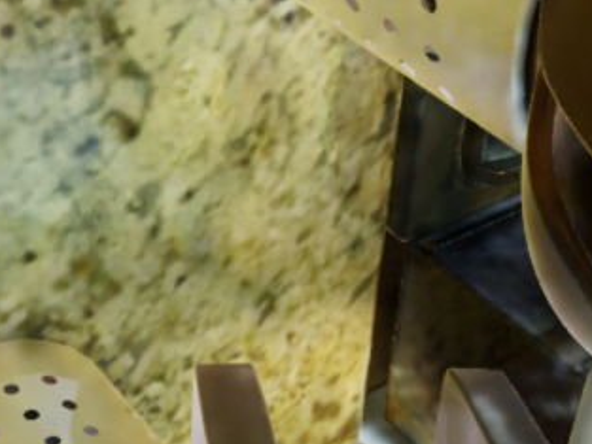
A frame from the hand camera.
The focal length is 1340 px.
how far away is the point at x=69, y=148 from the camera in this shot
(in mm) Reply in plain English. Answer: The camera sees the point at x=69, y=148 at a depth of 466 mm.
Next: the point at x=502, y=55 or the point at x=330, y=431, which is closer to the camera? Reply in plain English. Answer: Looking at the point at x=502, y=55 and the point at x=330, y=431, what sits nearer the lens is the point at x=502, y=55.
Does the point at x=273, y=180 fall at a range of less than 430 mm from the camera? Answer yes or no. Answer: no
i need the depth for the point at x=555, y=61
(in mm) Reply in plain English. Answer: The camera depth at the point at x=555, y=61 is 270 mm.
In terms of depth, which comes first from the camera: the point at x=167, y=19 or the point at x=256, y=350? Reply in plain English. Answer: When the point at x=167, y=19 and the point at x=256, y=350 are compared by distance to the camera, the closer is the point at x=167, y=19.
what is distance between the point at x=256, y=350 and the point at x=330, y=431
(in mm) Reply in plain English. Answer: The straight-line distance between the point at x=256, y=350 and the point at x=330, y=431 is 94 mm.
